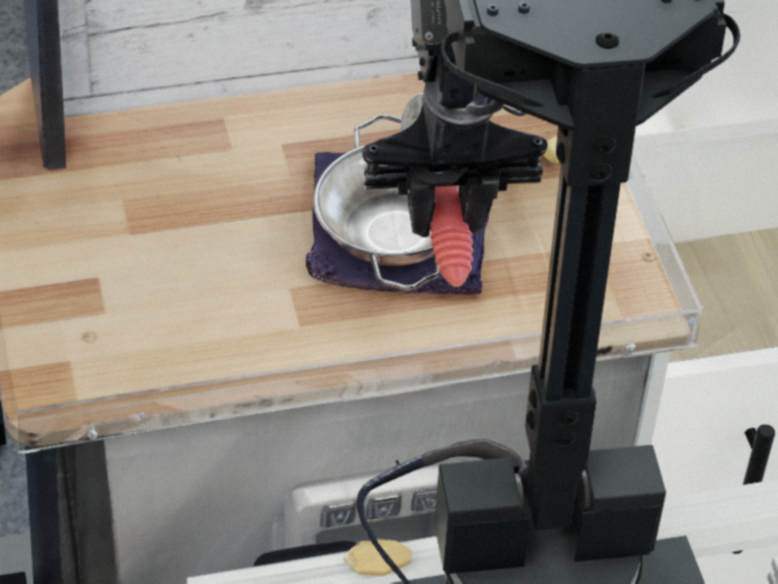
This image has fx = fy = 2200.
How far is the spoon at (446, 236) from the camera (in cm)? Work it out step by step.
True size ≈ 2.4 cm
Edges: (430, 239), (471, 233)
Apparent size = √((471 - 430)² + (239 - 233)²) = 41 px
Distance = focal length × true size / apparent size = 2200 × 2.4 / 41 = 128.8 cm
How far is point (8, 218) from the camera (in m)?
1.328
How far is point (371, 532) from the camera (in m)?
1.042
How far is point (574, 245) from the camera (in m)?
0.890
